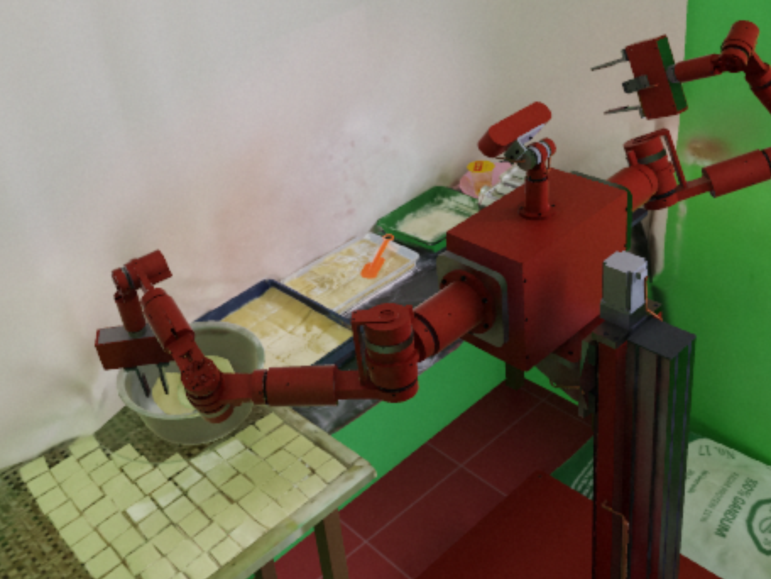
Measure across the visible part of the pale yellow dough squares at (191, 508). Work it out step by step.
Real span ~ 47.8 cm
Opposite edges: (40, 508), (297, 508)
Span in the image = 297 - 40 = 257 px
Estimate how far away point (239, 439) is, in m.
1.776
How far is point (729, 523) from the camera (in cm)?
220.4
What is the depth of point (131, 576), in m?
1.520
